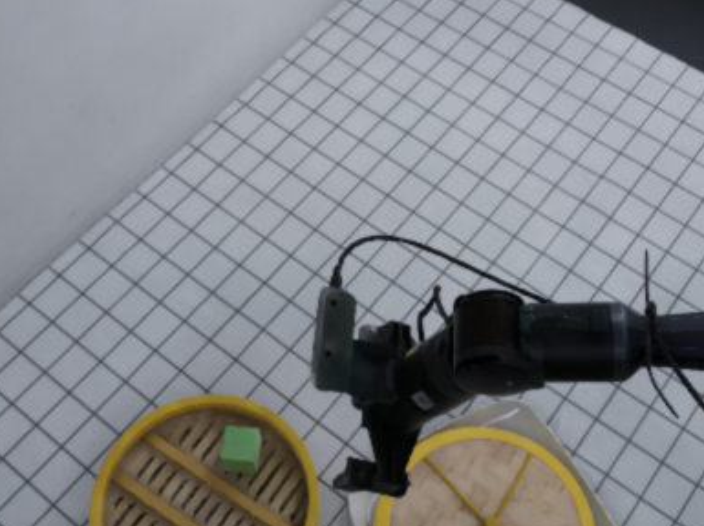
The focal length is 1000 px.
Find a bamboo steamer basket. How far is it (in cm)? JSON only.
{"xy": [165, 422], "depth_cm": 104.1}
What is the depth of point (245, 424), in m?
1.041
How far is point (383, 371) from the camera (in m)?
0.804
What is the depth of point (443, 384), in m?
0.750
